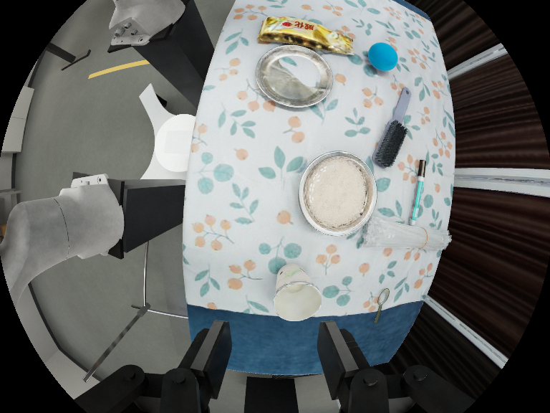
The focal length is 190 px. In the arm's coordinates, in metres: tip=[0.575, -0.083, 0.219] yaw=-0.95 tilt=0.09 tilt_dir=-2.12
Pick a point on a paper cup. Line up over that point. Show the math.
Paper cup: pixel (304, 295)
Spot straight below the gripper: (269, 227)
Error right in the picture ≈ 0.056 m
Error up in the picture ≈ -0.115 m
Picture right, in the arm's axes = (cos(yaw), sin(yaw)) = (cos(-0.95), sin(-0.95)) = (0.582, -0.813)
Picture up, in the arm's axes = (-sin(yaw), cos(yaw)) = (0.813, 0.582)
Move = error right * picture right + error up * picture up = 0.056 * (0.582, -0.813) + (-0.115) * (0.813, 0.582) = (-0.061, -0.112) m
Target = tip + move = (0.575, -0.083) + (-0.061, -0.112) = (0.514, -0.195) m
Length of the move = sqrt((-0.061)^2 + (-0.112)^2) = 0.128 m
Lined up before the move (within 0.02 m)? 0.128 >= 0.02, so no
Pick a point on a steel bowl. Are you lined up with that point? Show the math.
Steel bowl: pixel (349, 229)
Spot straight below the gripper: (269, 227)
Error right in the picture ≈ 0.128 m
Error up in the picture ≈ 0.002 m
Picture right, in the arm's axes = (cos(yaw), sin(yaw)) = (cos(-0.95), sin(-0.95)) = (0.582, -0.813)
Picture up, in the arm's axes = (-sin(yaw), cos(yaw)) = (0.813, 0.582)
Move = error right * picture right + error up * picture up = 0.128 * (0.582, -0.813) + 0.002 * (0.813, 0.582) = (0.076, -0.103) m
Target = tip + move = (0.575, -0.083) + (0.076, -0.103) = (0.651, -0.186) m
Length of the move = sqrt(0.076^2 + (-0.103)^2) = 0.128 m
Lined up (within 0.02 m)? 0.128 >= 0.02, so no
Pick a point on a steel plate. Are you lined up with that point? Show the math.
Steel plate: pixel (273, 71)
Spot straight below the gripper: (269, 227)
Error right in the picture ≈ 0.006 m
Error up in the picture ≈ 0.282 m
Picture right, in the arm's axes = (cos(yaw), sin(yaw)) = (cos(-0.95), sin(-0.95)) = (0.582, -0.813)
Picture up, in the arm's axes = (-sin(yaw), cos(yaw)) = (0.813, 0.582)
Move = error right * picture right + error up * picture up = 0.006 * (0.582, -0.813) + 0.282 * (0.813, 0.582) = (0.233, 0.159) m
Target = tip + move = (0.575, -0.083) + (0.233, 0.159) = (0.808, 0.076) m
Length of the move = sqrt(0.233^2 + 0.159^2) = 0.282 m
Lined up (within 0.02 m)? 0.282 >= 0.02, so no
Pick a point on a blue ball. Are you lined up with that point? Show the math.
Blue ball: pixel (379, 50)
Spot straight below the gripper: (269, 227)
Error right in the picture ≈ 0.201 m
Error up in the picture ≈ 0.333 m
Picture right, in the arm's axes = (cos(yaw), sin(yaw)) = (cos(-0.95), sin(-0.95)) = (0.582, -0.813)
Picture up, in the arm's axes = (-sin(yaw), cos(yaw)) = (0.813, 0.582)
Move = error right * picture right + error up * picture up = 0.201 * (0.582, -0.813) + 0.333 * (0.813, 0.582) = (0.388, 0.030) m
Target = tip + move = (0.575, -0.083) + (0.388, 0.030) = (0.963, -0.053) m
Length of the move = sqrt(0.388^2 + 0.030^2) = 0.389 m
Lined up (within 0.02 m)? 0.389 >= 0.02, so no
